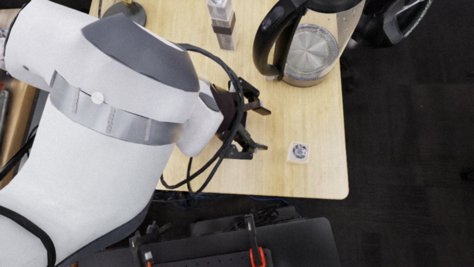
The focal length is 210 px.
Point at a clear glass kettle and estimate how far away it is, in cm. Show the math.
Location: (299, 36)
Edges: (253, 43), (347, 43)
Apparent span = 347 - 253 = 94 px
True span ≈ 18.2 cm
Depth = focal length × true span / apparent span = 210 × 18.2 / 94 = 40.7 cm
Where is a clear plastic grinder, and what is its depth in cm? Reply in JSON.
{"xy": [219, 20], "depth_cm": 47.2}
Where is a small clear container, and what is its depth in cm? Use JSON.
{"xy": [301, 157], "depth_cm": 41.5}
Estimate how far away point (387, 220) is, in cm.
113.3
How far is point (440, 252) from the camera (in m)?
1.074
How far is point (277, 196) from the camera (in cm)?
122.4
